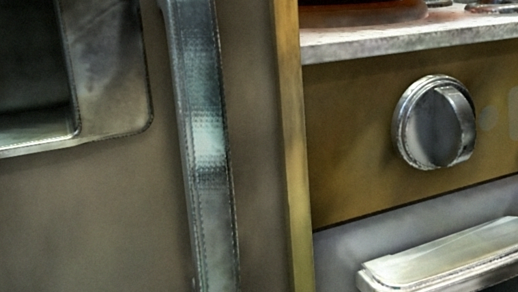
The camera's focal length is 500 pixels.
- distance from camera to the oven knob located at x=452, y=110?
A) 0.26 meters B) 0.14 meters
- A)
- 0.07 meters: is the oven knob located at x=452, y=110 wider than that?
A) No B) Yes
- A)
